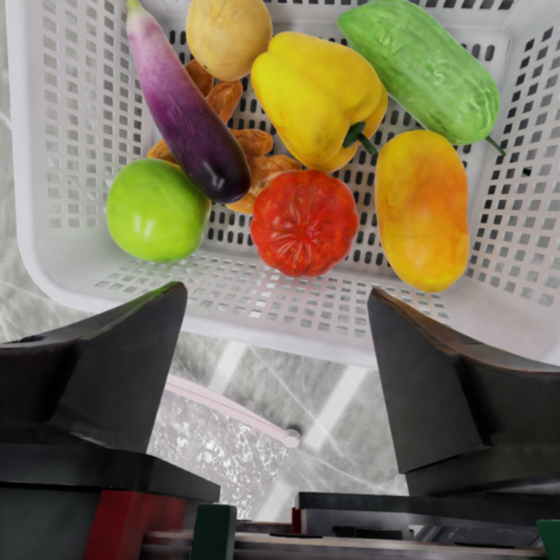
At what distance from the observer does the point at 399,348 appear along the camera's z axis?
0.11 meters

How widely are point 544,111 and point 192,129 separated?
0.724ft

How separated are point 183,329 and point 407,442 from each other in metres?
0.15

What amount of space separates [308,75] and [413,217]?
0.364ft

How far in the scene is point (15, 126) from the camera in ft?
0.68

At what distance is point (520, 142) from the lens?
0.25m

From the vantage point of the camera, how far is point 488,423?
68 mm

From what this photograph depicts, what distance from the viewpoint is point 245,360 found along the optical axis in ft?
1.08

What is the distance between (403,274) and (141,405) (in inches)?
7.63

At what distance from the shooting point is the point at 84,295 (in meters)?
0.22

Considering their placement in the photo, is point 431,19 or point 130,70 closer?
point 431,19

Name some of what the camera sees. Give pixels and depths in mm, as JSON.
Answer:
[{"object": "orange yellow mango", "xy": [426, 179], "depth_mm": 212}, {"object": "red orange vegetable", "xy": [301, 217], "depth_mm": 222}, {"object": "yellow bell pepper", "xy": [314, 121], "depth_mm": 199}, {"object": "purple eggplant", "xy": [210, 165], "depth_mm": 223}, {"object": "white plastic basket", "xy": [75, 259], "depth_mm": 249}, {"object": "green apple", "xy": [146, 192], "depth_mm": 228}]

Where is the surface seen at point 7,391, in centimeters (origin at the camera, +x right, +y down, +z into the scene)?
(-5.1, 2.1, 6.2)

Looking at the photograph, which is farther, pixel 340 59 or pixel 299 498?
pixel 340 59

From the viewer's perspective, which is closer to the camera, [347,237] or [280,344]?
[280,344]

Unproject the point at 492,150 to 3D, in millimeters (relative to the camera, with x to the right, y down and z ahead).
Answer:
(156, -95, 241)

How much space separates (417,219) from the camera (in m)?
0.22

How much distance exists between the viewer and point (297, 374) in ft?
1.06
